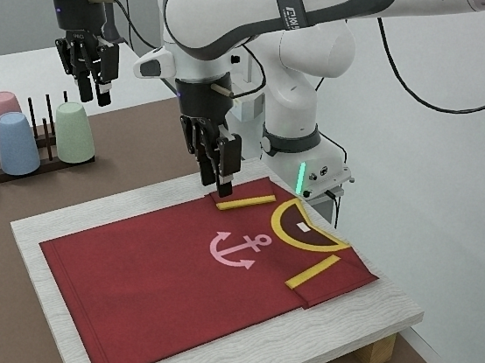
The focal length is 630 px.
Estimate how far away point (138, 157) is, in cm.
137.6
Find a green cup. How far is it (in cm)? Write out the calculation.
Position in the image: (77, 149)
Endpoints: (69, 101), (77, 162)
Apparent span = √((77 - 69)² + (162 - 101)²) = 62 px
Physical span ≈ 12.6 cm
Depth = focal length × physical span / apparent span = 630 × 12.6 / 62 = 128.0 cm
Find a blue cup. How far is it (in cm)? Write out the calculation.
Position in the image: (17, 148)
Endpoints: (10, 112), (22, 174)
Apparent span = √((22 - 10)² + (174 - 112)²) = 63 px
Physical span ≈ 12.7 cm
Depth = focal length × physical span / apparent span = 630 × 12.7 / 63 = 127.0 cm
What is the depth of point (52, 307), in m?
0.85
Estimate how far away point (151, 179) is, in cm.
130.1
